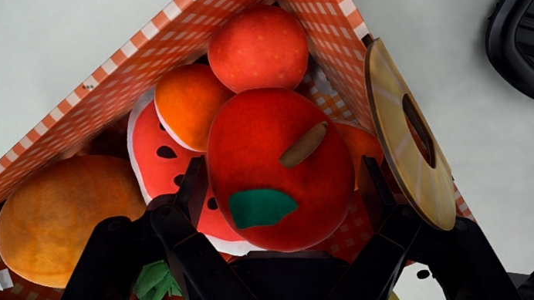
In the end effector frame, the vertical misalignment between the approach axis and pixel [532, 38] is 5.5 cm up.
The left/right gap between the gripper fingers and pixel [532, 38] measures 16.7 cm right.
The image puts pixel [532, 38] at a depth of 20.0 cm.
